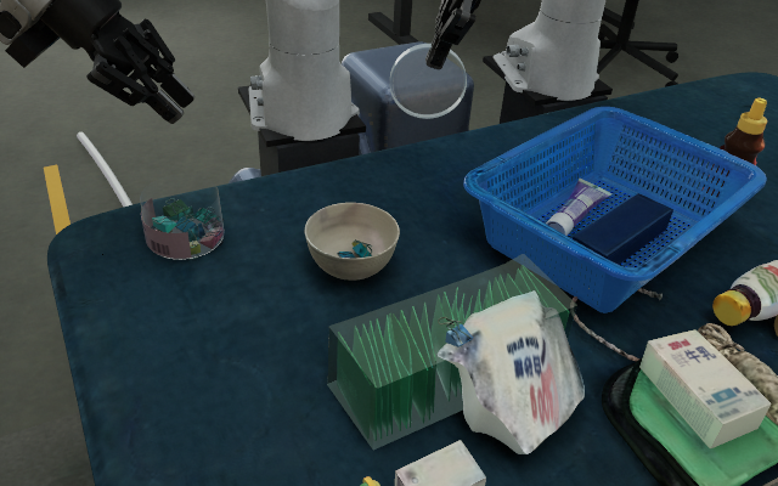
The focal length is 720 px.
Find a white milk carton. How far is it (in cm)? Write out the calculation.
Position in the image: (710, 390)
Edges: (677, 411), (728, 360)
Span in the image = √((728 − 677)² + (411 − 360)²) = 72 px
Physical span ≈ 7.5 cm
Depth = focal length × physical span / span in the image = 720 × 7.5 / 72 = 75.0 cm
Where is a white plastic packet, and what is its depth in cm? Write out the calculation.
Position in the image: (535, 377)
Edges: (488, 308), (540, 443)
Span in the image = √((540 − 488)² + (443 − 308)²) = 145 px
Physical span ≈ 13.9 cm
Depth = focal length × physical span / span in the image = 720 × 13.9 / 145 = 69.0 cm
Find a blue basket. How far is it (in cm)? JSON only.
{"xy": [506, 207], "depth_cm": 87.8}
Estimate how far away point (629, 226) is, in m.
0.96
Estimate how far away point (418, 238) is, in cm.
98.7
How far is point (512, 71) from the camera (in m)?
1.41
